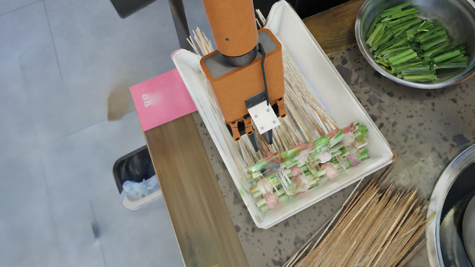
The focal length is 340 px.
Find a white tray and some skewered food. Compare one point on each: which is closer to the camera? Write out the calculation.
White tray: pixel (191, 60), depth ≈ 63.5 cm
Skewered food: pixel (265, 171), depth ≈ 49.5 cm
Depths: 49.5 < 63.5
Answer: skewered food
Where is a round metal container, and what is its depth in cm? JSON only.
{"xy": [447, 253], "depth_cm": 57.0}
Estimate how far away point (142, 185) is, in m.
1.251
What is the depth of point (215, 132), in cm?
56.3
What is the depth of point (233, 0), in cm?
27.2
